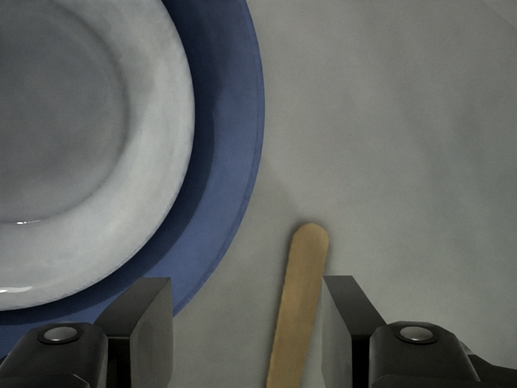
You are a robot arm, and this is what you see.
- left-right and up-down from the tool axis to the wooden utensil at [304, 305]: Right: 2.4 centimeters, down: 3.2 centimeters
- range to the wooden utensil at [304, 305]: 23.7 centimeters
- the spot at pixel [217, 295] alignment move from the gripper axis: Left: 1.6 centimeters, down: 2.6 centimeters
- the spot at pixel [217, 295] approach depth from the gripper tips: 11.4 centimeters
